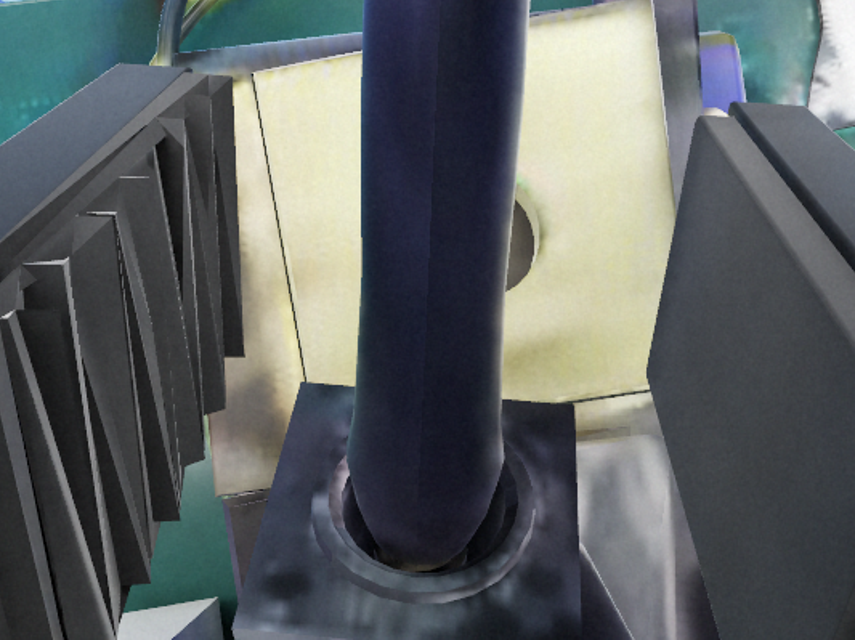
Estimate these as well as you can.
(1) Is the surface at (541, 493) sitting left or right of the fingertips?
Solution: right
(2) what's the in-plane offset to the surface at (170, 634) from the tool tip's line
I need it in inches. Just the number. Use signs: + is right and down.
Solution: [-2.7, 5.6]
(3) In 3D, how far are the fingertips from the surface at (392, 554)? I need it in inches. Just the number.
Solution: 1.9
(4) What's the along-axis gap between the gripper tips and the surface at (541, 493)? I need it in inches. Just the number.
Solution: 0.5
(5) Along the approach direction, how far must the gripper still advance to reach the surface at (170, 634)? I need it in inches. Just the number.
Solution: 2.9
